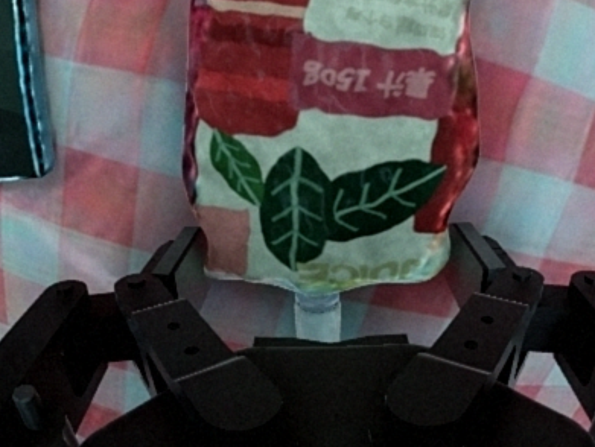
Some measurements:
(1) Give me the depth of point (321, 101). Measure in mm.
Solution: 112 mm.
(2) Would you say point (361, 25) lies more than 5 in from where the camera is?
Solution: No.
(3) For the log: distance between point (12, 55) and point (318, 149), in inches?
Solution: 4.3 in.
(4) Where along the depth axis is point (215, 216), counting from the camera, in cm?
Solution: 13.2 cm.
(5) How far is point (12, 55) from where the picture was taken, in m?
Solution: 0.127 m.
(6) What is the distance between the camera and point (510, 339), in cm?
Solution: 7.3 cm.
